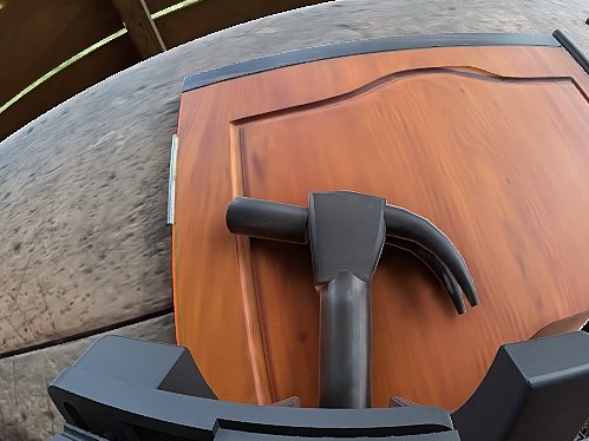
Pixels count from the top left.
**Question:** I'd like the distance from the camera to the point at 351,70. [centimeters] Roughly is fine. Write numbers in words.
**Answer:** twenty-six centimetres

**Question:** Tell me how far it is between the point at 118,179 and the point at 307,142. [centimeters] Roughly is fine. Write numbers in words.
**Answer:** seventeen centimetres

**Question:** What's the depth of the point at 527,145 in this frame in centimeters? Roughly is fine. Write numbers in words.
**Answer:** twenty centimetres

